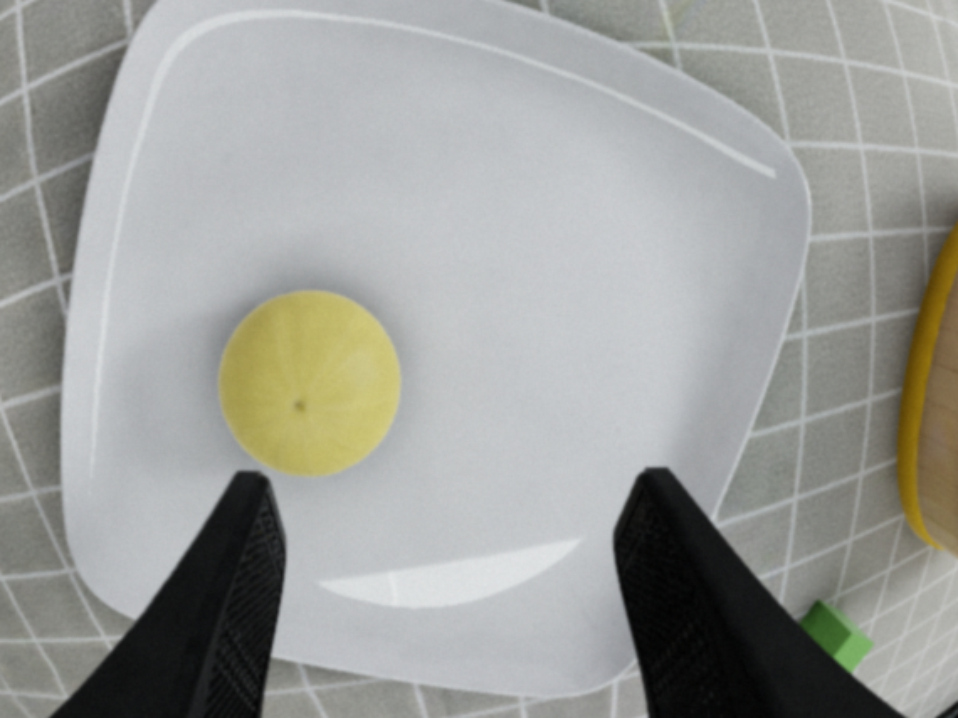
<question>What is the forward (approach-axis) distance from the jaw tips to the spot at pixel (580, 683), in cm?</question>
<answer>1.3 centimetres in the pointing direction.</answer>
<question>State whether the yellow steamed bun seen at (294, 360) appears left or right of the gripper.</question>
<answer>Left!</answer>
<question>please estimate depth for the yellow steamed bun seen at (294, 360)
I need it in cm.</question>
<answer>Roughly 13.8 centimetres from the viewpoint.</answer>
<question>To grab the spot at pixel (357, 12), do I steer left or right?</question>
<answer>Left, I think.</answer>
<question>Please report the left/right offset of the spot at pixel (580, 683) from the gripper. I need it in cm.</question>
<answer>It comes to 6.1 centimetres to the right.</answer>
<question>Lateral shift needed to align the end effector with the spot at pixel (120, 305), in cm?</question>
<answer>Approximately 10.5 centimetres to the left.</answer>
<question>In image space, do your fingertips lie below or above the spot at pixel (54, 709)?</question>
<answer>The fingertips appear above the spot at pixel (54, 709) in the picture.</answer>
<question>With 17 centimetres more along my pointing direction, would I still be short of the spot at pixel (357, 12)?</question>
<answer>No.</answer>
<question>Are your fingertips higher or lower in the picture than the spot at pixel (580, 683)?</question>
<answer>The fingertips are higher in the picture.</answer>
